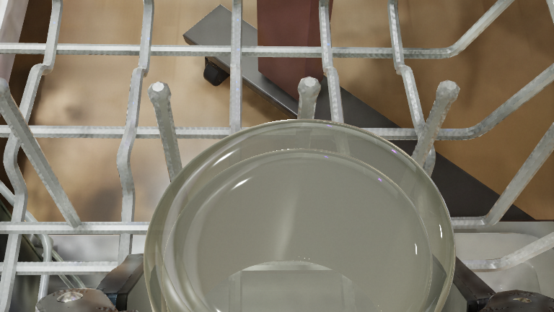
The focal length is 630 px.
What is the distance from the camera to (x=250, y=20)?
1.05 meters

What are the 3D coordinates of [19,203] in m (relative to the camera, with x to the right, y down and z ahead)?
(-0.098, 0.018, 0.240)

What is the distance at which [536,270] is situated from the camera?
61.6cm

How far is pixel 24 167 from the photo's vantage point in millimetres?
907

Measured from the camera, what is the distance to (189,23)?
1.04m

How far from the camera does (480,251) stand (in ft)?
2.05

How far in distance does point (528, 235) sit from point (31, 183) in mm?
653

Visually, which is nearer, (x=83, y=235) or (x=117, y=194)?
(x=83, y=235)

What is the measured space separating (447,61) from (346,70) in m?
0.17

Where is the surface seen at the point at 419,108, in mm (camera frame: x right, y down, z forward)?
(57, -19, 253)

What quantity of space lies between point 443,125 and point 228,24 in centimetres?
35.8

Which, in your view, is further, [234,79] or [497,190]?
[497,190]

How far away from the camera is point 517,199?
90.5cm

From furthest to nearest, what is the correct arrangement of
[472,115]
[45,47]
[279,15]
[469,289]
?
1. [472,115]
2. [279,15]
3. [45,47]
4. [469,289]

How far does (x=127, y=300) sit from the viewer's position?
0.383 feet

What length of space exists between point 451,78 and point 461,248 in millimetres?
446

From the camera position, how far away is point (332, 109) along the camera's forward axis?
253mm

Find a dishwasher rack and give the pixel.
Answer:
[8, 105]
